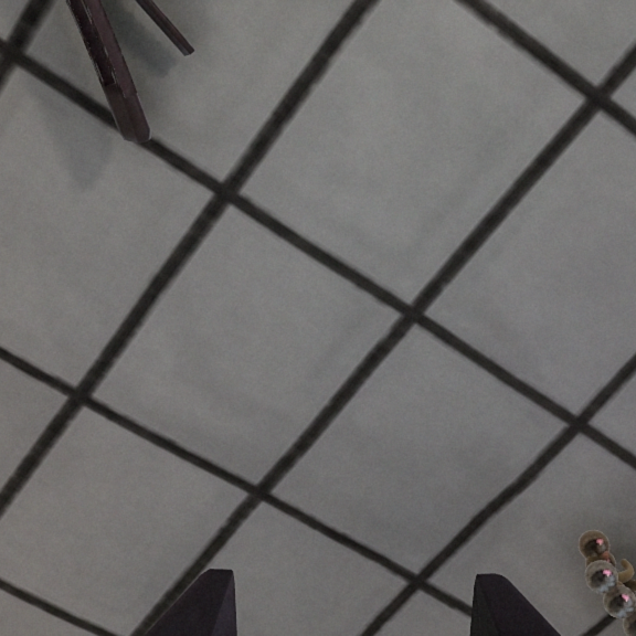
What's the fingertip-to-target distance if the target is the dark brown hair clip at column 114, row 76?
Distance is 83mm.
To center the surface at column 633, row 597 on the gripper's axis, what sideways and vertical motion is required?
Go 50mm right and 45mm down.
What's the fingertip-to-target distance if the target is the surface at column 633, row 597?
Distance is 87mm.
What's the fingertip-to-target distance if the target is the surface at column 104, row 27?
Distance is 87mm.
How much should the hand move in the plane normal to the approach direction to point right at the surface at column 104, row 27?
The gripper should go 36mm left and 52mm up.
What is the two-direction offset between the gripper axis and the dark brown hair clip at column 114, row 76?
You'd move 35mm left and 45mm up.
